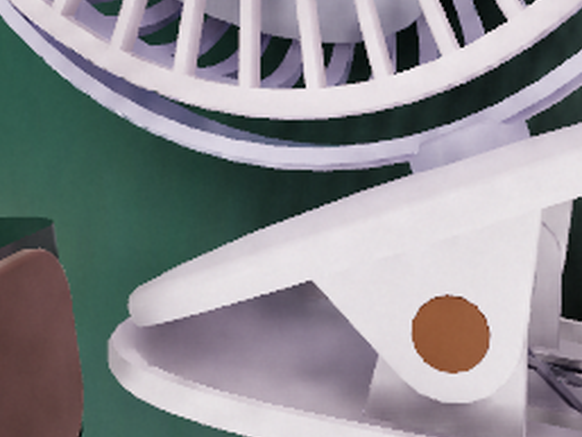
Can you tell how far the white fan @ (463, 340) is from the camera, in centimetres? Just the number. 10.9
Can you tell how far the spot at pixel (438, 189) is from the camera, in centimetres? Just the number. 11.0
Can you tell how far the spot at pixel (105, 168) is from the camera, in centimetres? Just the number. 21.1
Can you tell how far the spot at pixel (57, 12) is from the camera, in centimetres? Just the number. 14.0
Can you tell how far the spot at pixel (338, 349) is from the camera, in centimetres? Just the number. 15.0
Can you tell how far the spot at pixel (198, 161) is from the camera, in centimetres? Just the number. 20.1
